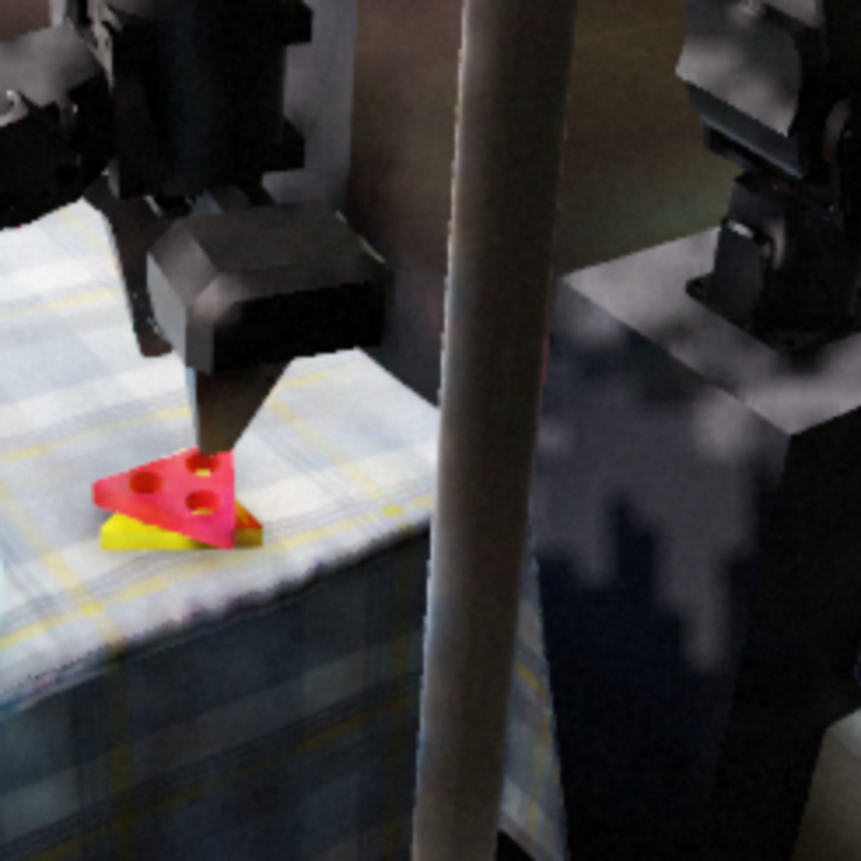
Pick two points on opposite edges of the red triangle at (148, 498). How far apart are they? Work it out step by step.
Actual size: about 4.7 cm
Opposite edges: (91, 498), (233, 498)
Apparent size = 233 - 91 = 142 px
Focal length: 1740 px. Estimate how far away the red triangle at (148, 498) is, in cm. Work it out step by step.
Depth = focal length * actual size / apparent size = 1740 * 4.7 / 142 = 57.6 cm
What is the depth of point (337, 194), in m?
1.146
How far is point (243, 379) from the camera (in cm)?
53.9
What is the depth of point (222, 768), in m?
0.588
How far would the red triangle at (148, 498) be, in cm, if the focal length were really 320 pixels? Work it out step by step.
Depth = focal length * actual size / apparent size = 320 * 4.7 / 142 = 10.6 cm
